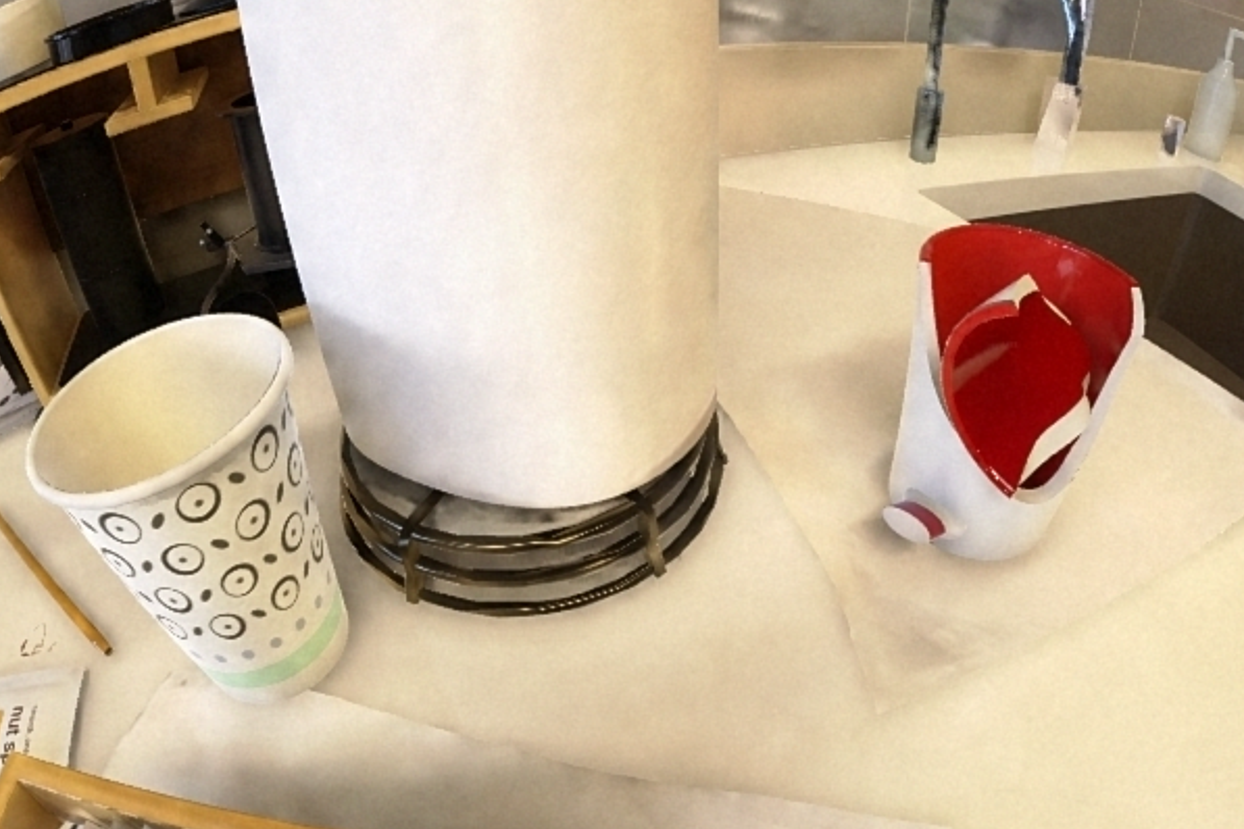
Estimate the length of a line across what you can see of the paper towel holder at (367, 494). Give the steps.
Physical size ≈ 14.6 cm
Edge pixels: (344, 525), (712, 510)
Apparent size = √((712 - 344)² + (525 - 510)²) = 368 px
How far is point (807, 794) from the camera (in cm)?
21.8
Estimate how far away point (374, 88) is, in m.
0.159
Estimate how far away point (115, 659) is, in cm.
24.6
